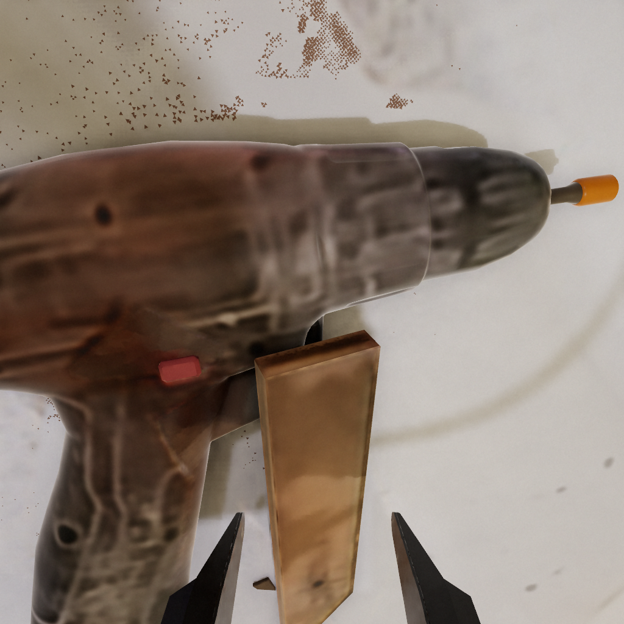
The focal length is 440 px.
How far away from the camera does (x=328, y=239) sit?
0.10 meters

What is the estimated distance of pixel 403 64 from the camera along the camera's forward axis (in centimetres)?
13.9

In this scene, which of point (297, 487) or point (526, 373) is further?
point (526, 373)

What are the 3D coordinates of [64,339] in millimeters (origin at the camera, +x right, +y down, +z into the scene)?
(-57, 6, 100)

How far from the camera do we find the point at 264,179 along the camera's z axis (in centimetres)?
10.0

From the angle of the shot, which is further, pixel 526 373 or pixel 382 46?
pixel 526 373

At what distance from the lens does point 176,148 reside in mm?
101

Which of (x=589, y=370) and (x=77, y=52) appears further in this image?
(x=589, y=370)

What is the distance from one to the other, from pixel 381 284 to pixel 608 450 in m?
0.18

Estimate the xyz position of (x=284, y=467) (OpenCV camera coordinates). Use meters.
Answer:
(-0.008, 0.046, 0.129)

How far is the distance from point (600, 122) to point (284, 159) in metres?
0.13

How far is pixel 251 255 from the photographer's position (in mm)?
100

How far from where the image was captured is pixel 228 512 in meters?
0.18

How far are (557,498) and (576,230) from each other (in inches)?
5.36

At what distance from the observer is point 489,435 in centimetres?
19.7

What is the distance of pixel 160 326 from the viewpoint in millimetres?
103

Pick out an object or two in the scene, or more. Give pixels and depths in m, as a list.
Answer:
- light brown wood offcut [320, 554]: 0.167 m

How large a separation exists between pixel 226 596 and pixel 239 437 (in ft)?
0.23
